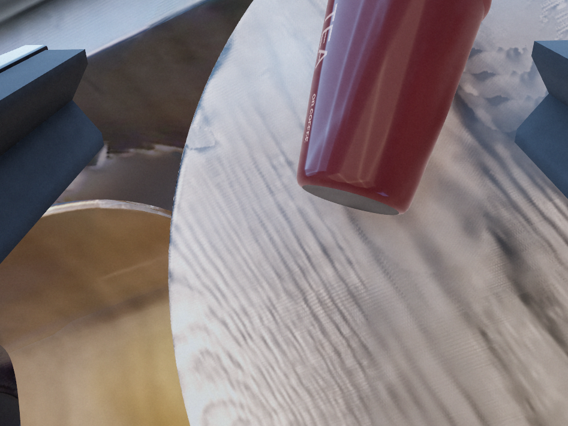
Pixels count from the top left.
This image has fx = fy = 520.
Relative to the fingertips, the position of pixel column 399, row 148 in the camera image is lower.
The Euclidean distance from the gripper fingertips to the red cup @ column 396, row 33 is 5.9 in.
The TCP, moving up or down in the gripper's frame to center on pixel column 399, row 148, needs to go 2.6 in down.
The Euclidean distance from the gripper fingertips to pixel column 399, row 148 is 5.6 in.
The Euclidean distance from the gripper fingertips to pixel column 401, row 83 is 5.6 in.
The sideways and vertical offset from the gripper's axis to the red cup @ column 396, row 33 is 1.7 in to the right and 0.7 in down.
